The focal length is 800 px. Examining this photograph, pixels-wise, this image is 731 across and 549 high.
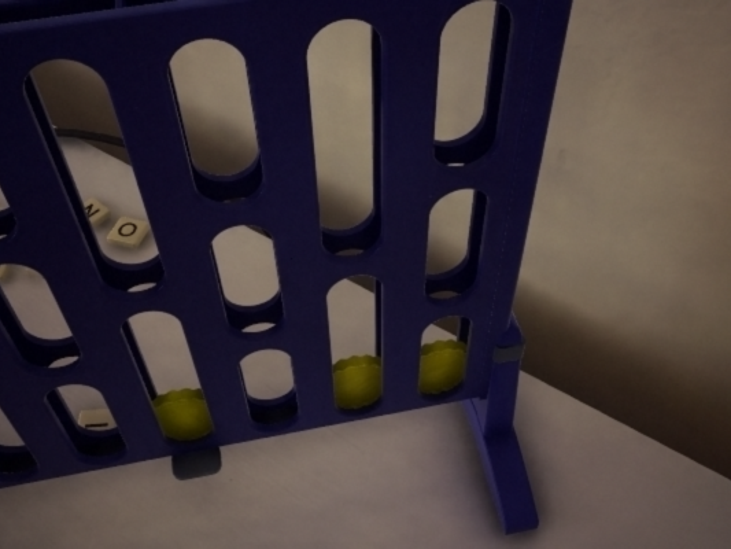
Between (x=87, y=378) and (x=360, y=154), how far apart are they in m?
0.252

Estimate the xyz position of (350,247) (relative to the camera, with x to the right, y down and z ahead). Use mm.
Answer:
(-5, -9, 272)

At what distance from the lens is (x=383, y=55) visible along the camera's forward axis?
20.4cm

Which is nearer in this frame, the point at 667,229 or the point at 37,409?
the point at 37,409

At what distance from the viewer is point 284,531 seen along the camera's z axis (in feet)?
1.162

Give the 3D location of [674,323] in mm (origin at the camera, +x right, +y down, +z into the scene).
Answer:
(156, 25, 407)

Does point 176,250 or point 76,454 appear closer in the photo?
point 176,250

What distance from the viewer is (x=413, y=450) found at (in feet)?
1.245

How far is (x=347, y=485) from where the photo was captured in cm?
36.8

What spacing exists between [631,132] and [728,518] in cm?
17.6

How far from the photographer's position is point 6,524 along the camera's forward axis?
358 millimetres

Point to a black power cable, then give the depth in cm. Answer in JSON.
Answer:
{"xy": [61, 133], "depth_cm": 53.3}

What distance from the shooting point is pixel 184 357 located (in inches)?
16.42

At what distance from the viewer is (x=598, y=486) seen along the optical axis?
0.367 m

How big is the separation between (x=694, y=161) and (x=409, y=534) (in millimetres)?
203

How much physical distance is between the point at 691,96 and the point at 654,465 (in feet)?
0.550

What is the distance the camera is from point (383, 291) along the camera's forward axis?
0.901 feet

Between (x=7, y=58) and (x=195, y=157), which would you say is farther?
(x=195, y=157)
